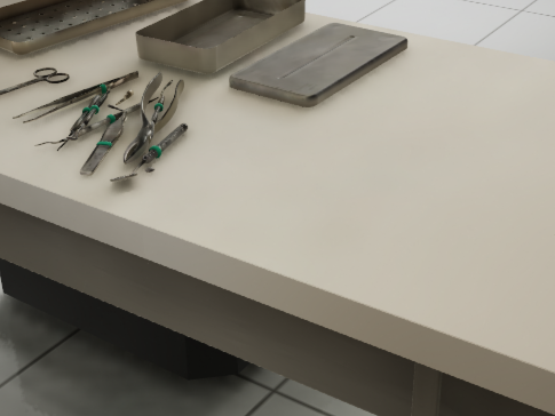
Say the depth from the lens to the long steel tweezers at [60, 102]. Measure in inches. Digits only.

37.9

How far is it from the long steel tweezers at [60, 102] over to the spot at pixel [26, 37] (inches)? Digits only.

8.4

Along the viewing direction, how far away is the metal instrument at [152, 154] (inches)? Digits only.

33.7

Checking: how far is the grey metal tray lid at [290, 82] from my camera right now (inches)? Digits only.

38.5

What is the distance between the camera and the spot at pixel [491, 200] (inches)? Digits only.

31.1

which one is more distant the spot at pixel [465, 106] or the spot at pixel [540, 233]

spot at pixel [465, 106]

